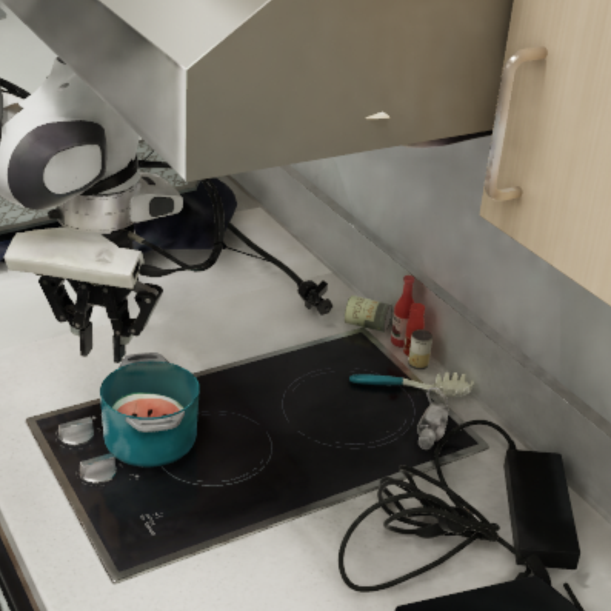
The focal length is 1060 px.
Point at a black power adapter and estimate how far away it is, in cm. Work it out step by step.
Location: (556, 527)
Endpoints: (509, 509), (570, 500)
Apparent size = √((570 - 509)² + (509 - 500)²) = 62 px
True size ≈ 7.4 cm
Distance from the camera = focal length × true size / apparent size = 1060 × 7.4 / 62 = 126.5 cm
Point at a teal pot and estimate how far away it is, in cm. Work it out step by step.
Location: (151, 436)
Endpoints: (101, 410), (198, 410)
Apparent size = 198 - 101 = 97 px
True size ≈ 10.9 cm
Distance from the camera = focal length × true size / apparent size = 1060 × 10.9 / 97 = 119.1 cm
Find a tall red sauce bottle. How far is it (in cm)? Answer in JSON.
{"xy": [400, 330], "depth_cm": 150.7}
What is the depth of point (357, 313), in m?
1.54
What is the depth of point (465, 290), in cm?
143.8
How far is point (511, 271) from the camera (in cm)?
134.5
